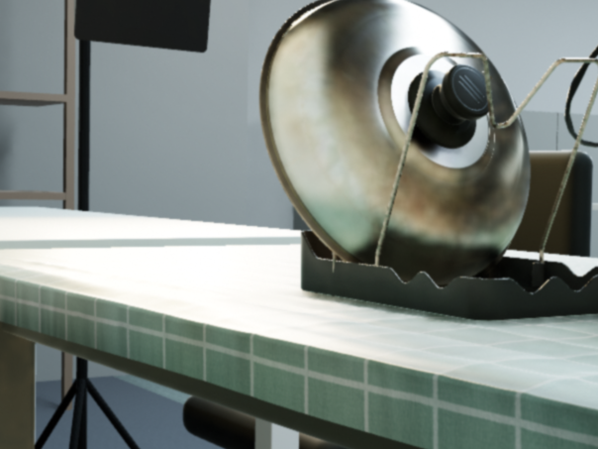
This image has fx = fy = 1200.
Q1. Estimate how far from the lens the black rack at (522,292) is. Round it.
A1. Around 25 inches

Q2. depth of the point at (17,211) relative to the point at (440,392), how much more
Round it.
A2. Around 71 inches

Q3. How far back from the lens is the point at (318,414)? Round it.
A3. Around 21 inches

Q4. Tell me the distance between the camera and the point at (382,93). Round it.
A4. Around 29 inches

